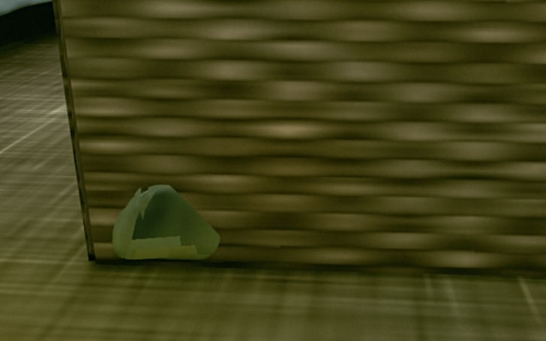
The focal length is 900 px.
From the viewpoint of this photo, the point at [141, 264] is 46.2 cm away.
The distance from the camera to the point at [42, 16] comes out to 171.4 cm.
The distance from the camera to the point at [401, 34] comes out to 41.4 cm.
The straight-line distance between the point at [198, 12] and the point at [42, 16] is 137.8 cm.
